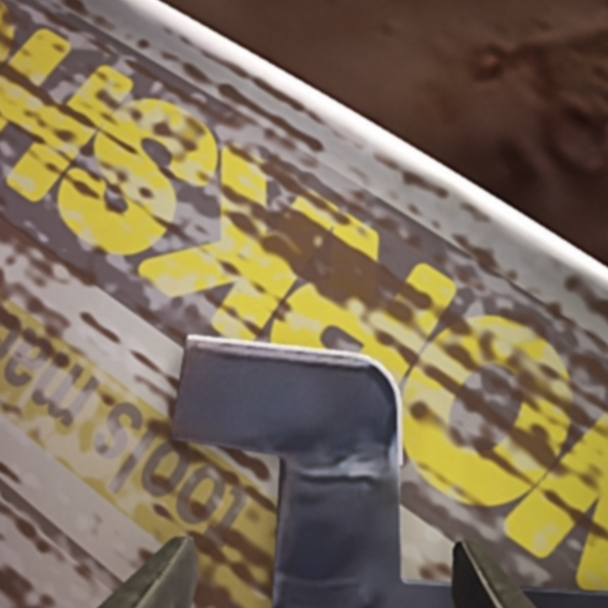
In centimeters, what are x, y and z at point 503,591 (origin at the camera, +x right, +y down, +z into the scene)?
(3.9, 5.6, 6.4)

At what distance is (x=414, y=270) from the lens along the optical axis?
0.416ft

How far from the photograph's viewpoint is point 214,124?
0.150 m

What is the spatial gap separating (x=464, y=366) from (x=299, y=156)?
9.3 centimetres

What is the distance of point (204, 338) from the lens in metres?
0.125

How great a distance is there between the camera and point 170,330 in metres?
0.130

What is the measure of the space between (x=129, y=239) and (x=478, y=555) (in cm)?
14.1

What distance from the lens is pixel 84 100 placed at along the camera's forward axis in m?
0.158

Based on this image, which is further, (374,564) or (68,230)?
(68,230)

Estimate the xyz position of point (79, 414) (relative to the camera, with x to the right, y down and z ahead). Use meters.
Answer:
(-0.072, 0.037, 0.125)

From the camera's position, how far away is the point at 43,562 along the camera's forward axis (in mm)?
114

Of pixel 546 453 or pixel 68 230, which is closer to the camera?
pixel 546 453

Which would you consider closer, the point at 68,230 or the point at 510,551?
the point at 510,551

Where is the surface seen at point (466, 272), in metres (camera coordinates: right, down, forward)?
(0.055, -0.009, 0.125)

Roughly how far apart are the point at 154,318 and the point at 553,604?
14.9cm

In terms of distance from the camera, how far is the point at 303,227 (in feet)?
0.443

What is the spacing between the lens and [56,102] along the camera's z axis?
6.26 inches

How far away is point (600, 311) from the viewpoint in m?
0.117

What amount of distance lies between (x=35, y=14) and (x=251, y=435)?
183mm

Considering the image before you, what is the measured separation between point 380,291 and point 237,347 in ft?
0.165

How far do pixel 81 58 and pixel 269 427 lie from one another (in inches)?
6.13
